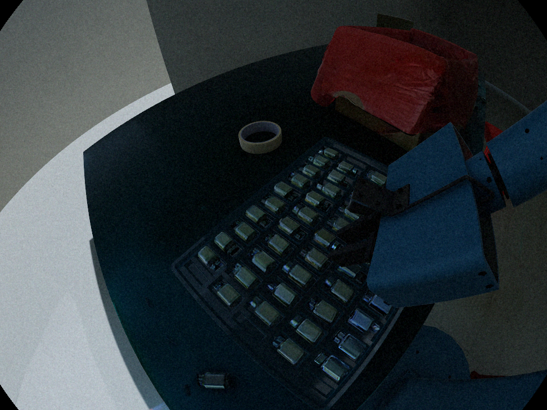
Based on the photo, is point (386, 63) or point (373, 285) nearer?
point (373, 285)

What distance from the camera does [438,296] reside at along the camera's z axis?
0.344 feet

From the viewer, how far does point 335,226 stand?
29.5cm

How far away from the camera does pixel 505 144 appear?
0.077m

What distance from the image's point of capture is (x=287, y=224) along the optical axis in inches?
11.83

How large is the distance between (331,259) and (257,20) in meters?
1.596

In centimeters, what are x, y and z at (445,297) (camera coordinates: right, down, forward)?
(10.8, 5.8, 10.2)

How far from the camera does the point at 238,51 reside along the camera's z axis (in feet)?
4.022

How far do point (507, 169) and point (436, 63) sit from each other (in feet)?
0.950

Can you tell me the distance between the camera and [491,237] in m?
0.090

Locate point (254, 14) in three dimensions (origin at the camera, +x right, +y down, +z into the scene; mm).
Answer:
(-121, -1265, 1091)

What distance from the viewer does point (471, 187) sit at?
3.76 inches

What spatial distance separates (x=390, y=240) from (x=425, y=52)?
33.6 centimetres

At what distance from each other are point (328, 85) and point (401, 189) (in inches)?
14.05

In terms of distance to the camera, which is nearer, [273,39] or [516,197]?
[516,197]

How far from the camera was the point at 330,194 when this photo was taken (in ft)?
1.090
